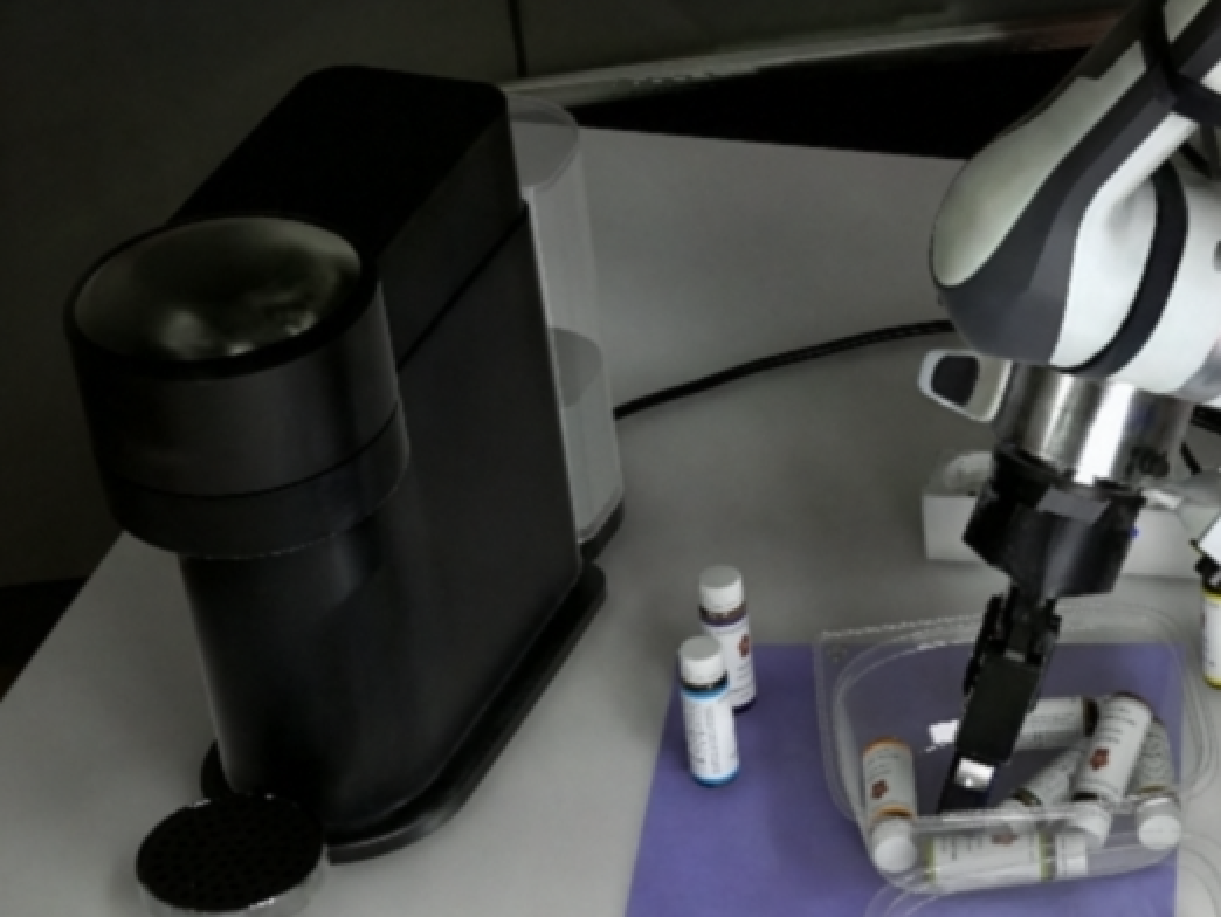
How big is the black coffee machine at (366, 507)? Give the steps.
Physical size ~ 34.2 cm
Edge pixels: (255, 128), (457, 814)
Size in the image = sqrt((457 - 255)**2 + (814 - 128)**2) = 715 px
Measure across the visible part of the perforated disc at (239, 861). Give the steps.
Physical size ~ 8.9 cm
Edge pixels: (140, 889), (324, 839)
Size in the image = sqrt((324 - 140)**2 + (889 - 839)**2) = 191 px
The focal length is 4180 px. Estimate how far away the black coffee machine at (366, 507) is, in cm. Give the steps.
Distance from the camera = focal length * physical size / size in the image = 4180 * 34.2 / 715 = 199.9 cm
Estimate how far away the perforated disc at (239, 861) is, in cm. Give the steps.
Distance from the camera = focal length * physical size / size in the image = 4180 * 8.9 / 191 = 194.8 cm
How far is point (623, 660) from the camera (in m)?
2.132
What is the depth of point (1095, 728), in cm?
199.7
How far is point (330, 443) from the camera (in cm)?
186.0
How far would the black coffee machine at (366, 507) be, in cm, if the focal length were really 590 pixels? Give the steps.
Distance from the camera = focal length * physical size / size in the image = 590 * 34.2 / 715 = 28.2 cm
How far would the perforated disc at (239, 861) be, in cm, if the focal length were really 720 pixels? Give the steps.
Distance from the camera = focal length * physical size / size in the image = 720 * 8.9 / 191 = 33.5 cm
